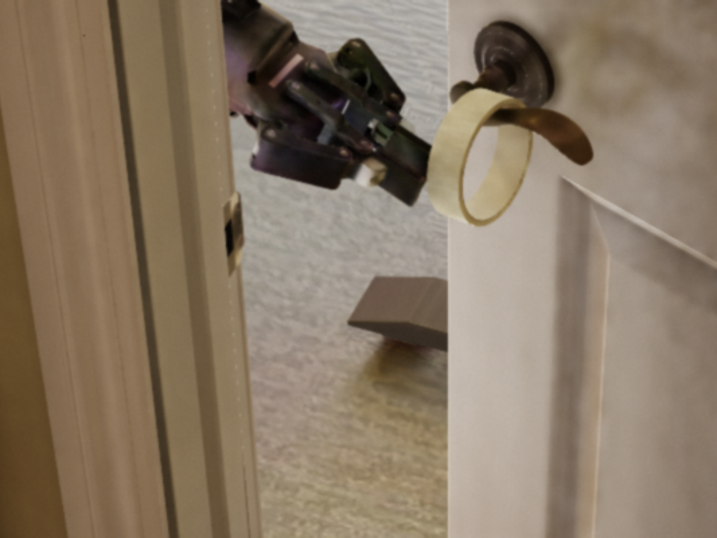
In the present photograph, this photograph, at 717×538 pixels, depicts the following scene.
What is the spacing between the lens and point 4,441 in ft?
5.182

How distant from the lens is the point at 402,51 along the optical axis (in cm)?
313.9

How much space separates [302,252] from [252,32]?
1.305 m

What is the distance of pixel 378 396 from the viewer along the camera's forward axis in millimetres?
2698

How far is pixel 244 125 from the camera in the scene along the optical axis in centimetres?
304.0

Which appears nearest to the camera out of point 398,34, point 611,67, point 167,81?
point 167,81

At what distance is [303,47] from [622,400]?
14.05 inches

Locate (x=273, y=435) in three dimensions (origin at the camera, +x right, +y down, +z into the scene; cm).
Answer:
(-9.0, 17.6, 265.9)

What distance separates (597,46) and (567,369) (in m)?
0.305

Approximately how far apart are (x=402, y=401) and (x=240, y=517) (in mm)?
1067

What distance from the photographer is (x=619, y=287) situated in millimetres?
1703

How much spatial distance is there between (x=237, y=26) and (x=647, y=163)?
10.95 inches

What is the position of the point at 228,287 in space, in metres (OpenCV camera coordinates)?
(-0.078, 0.011, 1.505)

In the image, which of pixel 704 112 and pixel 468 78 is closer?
pixel 704 112

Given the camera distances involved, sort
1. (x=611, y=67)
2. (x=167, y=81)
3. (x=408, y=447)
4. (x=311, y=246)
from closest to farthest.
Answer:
(x=167, y=81), (x=611, y=67), (x=408, y=447), (x=311, y=246)

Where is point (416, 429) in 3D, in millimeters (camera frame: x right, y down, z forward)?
(61, 170, 2660)

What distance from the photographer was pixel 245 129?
9.954ft

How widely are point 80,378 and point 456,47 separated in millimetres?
380

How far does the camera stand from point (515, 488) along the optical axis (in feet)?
6.317

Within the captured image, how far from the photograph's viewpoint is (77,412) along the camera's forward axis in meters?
1.501

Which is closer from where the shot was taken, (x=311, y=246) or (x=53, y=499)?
(x=53, y=499)

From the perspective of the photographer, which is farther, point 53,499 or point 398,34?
point 398,34

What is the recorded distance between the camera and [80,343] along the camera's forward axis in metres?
1.460
